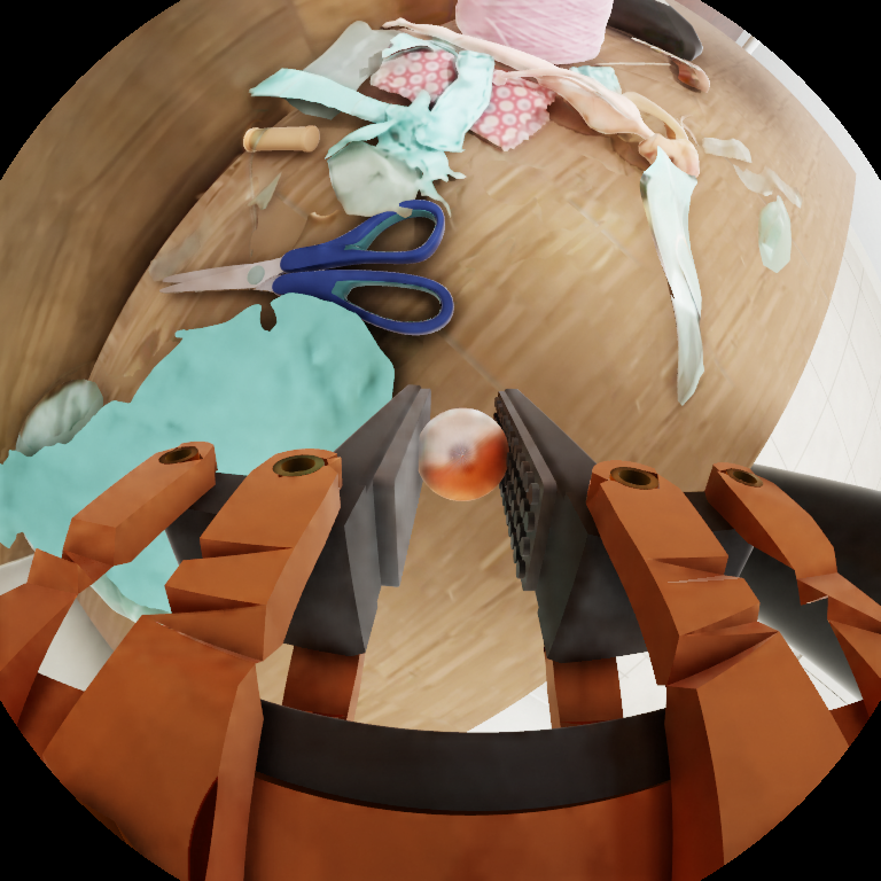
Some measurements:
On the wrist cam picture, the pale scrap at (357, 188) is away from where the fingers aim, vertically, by 11.4 cm up.
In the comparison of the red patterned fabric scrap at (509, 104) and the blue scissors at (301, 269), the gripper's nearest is the blue scissors.
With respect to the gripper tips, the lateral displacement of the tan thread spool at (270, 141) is 13.5 cm to the left.
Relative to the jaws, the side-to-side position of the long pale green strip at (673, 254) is 12.1 cm to the right.
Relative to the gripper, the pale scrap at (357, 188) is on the left.
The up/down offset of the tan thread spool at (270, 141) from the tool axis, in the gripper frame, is 17.6 cm up.
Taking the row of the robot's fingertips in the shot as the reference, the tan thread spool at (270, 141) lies above it.
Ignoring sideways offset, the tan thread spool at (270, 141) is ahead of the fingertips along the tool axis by 12.0 cm.
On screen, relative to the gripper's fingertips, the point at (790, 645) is lower.
